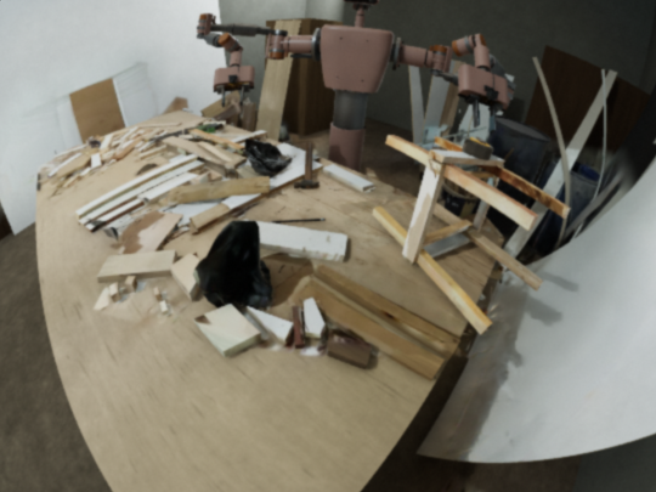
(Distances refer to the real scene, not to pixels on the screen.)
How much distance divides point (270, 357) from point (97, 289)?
52.8 cm

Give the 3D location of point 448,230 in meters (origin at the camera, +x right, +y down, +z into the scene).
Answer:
(0.353, -0.047, 0.809)

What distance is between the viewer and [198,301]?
63.4 centimetres

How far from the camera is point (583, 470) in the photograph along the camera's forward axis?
692 mm

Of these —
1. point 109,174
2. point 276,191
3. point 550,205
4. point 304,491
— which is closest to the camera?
point 304,491

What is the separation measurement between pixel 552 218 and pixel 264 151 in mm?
2081

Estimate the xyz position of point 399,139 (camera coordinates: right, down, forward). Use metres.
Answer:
(0.182, -0.279, 0.716)

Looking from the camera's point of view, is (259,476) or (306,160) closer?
(259,476)

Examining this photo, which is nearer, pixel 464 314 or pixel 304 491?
pixel 304 491

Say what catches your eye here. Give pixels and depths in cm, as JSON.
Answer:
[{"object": "flat batten", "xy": [386, 344], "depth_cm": 56.4}, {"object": "light wood beam", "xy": [201, 188], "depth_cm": 91.1}, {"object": "wooden batten", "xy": [412, 326], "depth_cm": 58.0}, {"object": "black bag", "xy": [222, 266], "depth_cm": 60.1}]

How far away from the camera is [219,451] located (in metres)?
0.391

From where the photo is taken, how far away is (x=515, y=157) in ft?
5.715

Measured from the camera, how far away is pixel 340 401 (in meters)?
0.481

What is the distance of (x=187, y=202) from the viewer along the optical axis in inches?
36.07

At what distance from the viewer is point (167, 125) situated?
5.361 ft

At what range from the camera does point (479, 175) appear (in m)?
0.684

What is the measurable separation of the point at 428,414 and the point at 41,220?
188.3 centimetres

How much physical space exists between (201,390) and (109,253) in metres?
0.557
